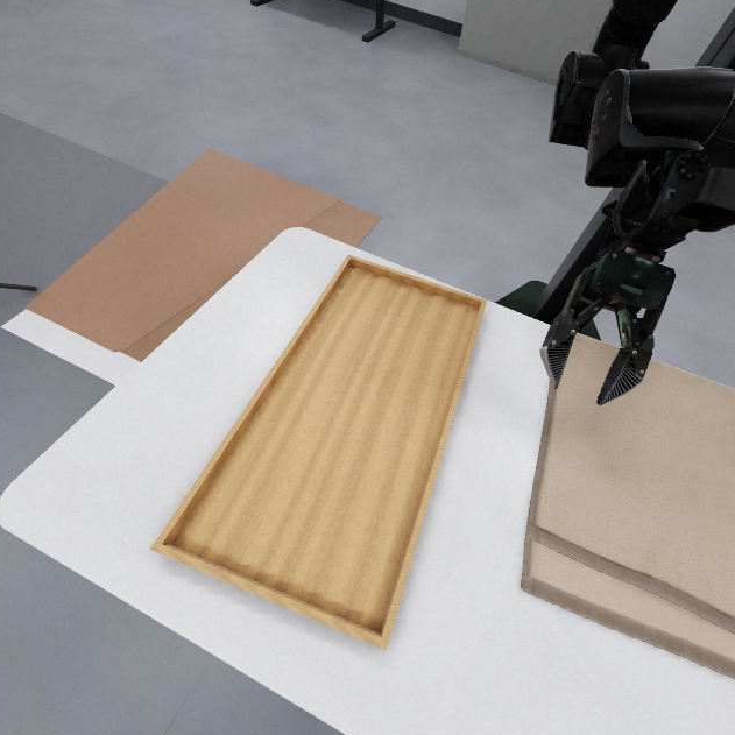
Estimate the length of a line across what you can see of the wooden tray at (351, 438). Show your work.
True size: about 47.5 cm
Opposite edges: (275, 589), (405, 284)
Size in pixels = sqrt((405 - 275)^2 + (589 - 284)^2) = 332 px
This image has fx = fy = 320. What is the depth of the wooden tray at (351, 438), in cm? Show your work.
Distance from the camera = focal length * true size / size in pixels = 320 * 47.5 / 332 = 45.8 cm
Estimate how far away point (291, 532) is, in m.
0.363
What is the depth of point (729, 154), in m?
0.601
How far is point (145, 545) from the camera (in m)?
0.349
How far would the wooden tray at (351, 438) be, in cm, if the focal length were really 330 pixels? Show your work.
Distance from the camera = focal length * true size / size in pixels = 330 * 47.5 / 332 = 47.2 cm
